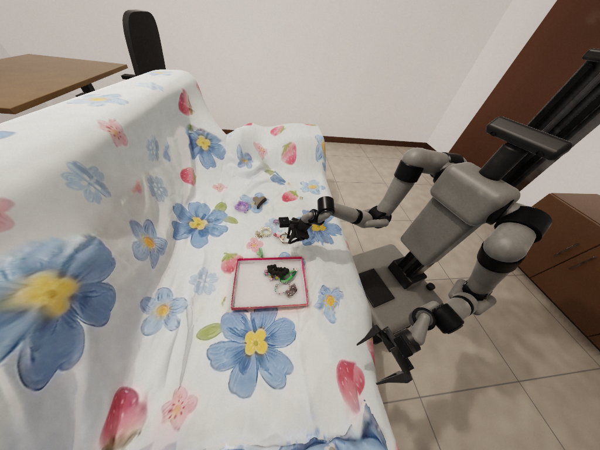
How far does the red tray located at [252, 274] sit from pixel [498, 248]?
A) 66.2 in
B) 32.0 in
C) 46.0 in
B)
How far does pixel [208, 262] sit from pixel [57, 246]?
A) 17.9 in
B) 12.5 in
A)
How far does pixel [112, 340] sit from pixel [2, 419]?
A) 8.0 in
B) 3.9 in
A)
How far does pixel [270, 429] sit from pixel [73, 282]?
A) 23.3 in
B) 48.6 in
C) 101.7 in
A)
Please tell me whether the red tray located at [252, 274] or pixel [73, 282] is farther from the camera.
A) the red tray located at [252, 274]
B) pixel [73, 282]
A)
